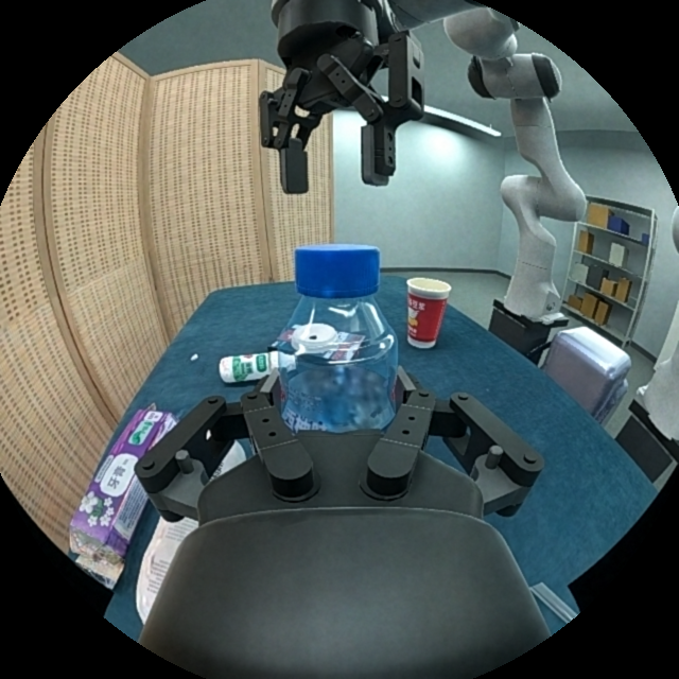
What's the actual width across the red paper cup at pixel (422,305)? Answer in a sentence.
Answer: That'd be about 2.4 inches.
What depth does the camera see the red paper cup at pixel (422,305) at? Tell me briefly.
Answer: Around 15.8 inches.
